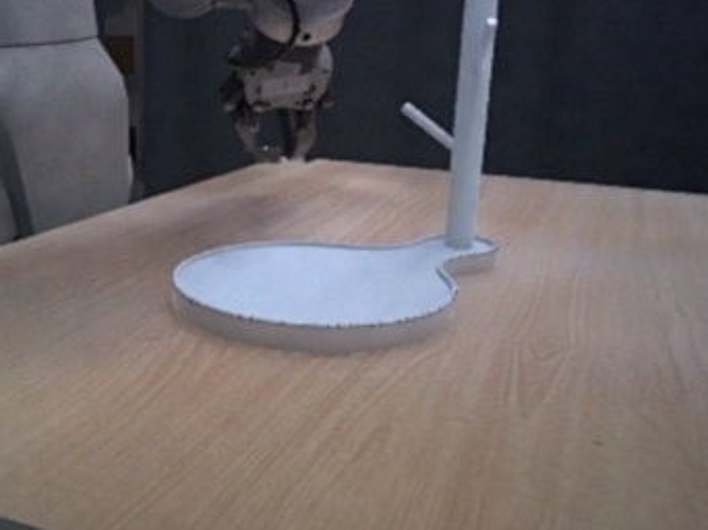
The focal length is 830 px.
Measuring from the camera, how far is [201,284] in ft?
1.571

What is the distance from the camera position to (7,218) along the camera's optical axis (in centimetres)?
67.8

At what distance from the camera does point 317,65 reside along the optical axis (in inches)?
26.17

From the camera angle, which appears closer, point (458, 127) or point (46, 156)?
point (458, 127)

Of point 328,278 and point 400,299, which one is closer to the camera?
point 400,299

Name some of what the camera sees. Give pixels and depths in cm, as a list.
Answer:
- white stand (396, 309): 45.6 cm

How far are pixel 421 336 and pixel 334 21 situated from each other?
27.9cm

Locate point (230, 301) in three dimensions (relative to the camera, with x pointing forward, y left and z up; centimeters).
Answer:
(45.3, 6.8, -2.0)

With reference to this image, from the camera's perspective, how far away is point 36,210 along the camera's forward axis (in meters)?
0.680

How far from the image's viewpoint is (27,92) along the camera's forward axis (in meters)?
0.651

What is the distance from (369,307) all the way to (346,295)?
2.4 cm

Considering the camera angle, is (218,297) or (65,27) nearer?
(218,297)

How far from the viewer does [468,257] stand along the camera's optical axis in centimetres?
57.2

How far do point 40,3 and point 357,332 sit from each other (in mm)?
432

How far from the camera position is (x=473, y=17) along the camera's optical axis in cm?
55.1

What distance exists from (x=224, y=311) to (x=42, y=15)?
381mm

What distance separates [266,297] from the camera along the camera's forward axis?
46.4cm

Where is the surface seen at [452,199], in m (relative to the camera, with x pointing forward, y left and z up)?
(0.586, -0.069, 0.046)
